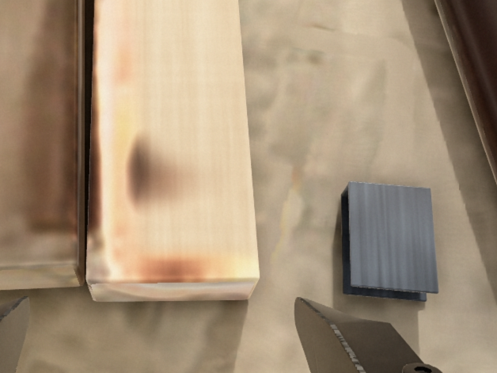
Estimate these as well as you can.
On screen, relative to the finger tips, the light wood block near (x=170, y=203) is higher.
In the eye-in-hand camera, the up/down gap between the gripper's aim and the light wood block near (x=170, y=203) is 2.2 centimetres up.
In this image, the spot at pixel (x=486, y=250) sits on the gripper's right.
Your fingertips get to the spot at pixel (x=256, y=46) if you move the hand 3.4 centimetres right, 6.7 centimetres up and 7.7 centimetres forward.
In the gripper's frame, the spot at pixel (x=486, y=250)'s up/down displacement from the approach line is 0.4 centimetres up.
